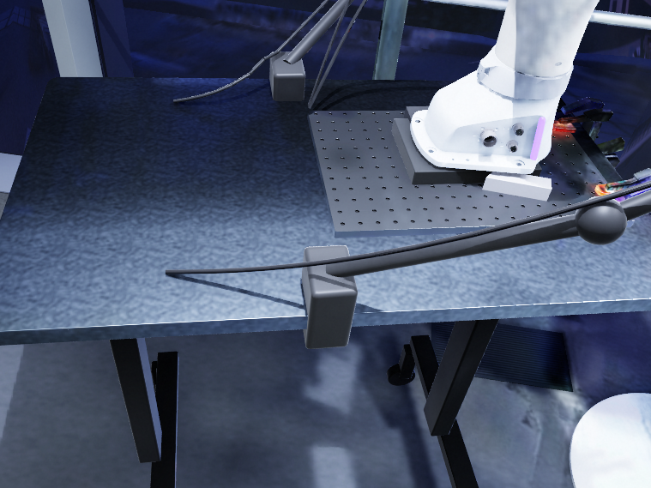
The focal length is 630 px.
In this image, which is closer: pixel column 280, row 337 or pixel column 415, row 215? Pixel column 415, row 215, by the look of it.
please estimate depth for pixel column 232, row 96 It's roughly 1.11 m from the lens.
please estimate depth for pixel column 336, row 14 Approximately 1.15 m.
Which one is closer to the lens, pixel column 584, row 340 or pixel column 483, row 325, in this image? Pixel column 483, row 325 is the nearer one.
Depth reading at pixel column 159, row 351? It's 1.91 m away.
